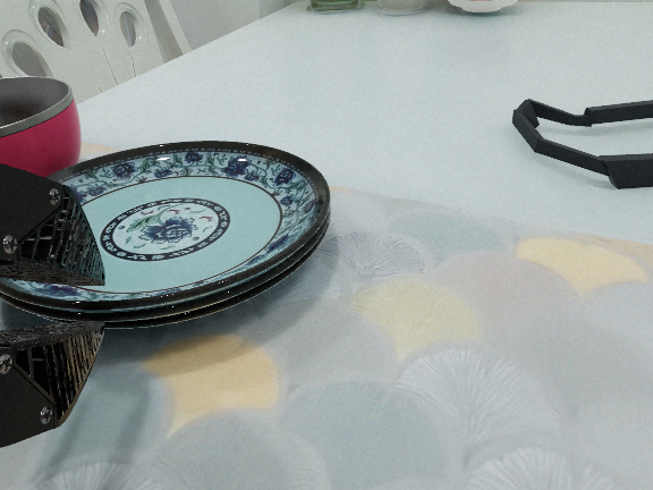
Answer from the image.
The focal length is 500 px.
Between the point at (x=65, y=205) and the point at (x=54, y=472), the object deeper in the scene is the point at (x=54, y=472).
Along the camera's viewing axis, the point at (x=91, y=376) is 21 centimeters out.
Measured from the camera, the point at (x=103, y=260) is 24 centimeters away.
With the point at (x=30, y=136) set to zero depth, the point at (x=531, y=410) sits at -9 centimeters.
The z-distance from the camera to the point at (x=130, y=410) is 19 centimeters.
